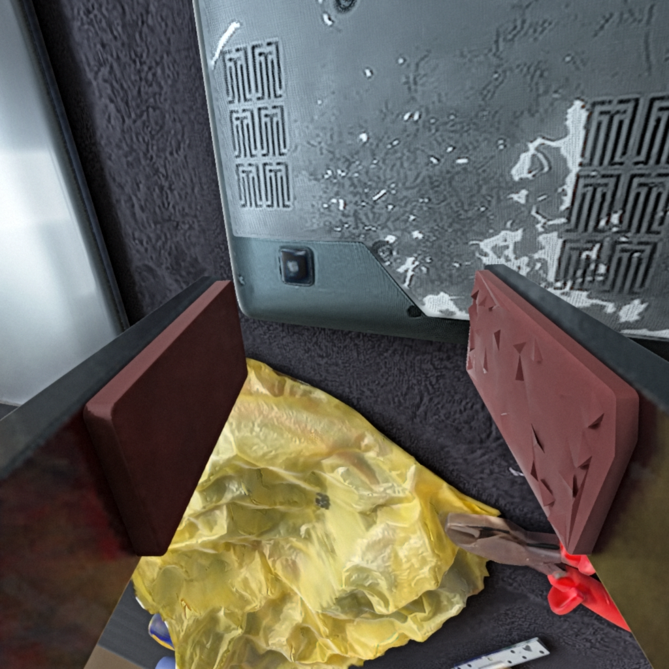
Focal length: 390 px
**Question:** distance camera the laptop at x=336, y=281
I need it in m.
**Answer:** 0.16 m.

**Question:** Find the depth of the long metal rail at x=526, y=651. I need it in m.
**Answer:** 0.23 m.

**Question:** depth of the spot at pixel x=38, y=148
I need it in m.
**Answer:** 0.19 m.

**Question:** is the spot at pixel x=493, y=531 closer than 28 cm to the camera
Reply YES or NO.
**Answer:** YES.

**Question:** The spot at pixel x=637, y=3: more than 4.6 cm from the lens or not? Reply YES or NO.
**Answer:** YES.

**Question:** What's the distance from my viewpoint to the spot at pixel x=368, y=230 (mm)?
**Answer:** 143 mm.

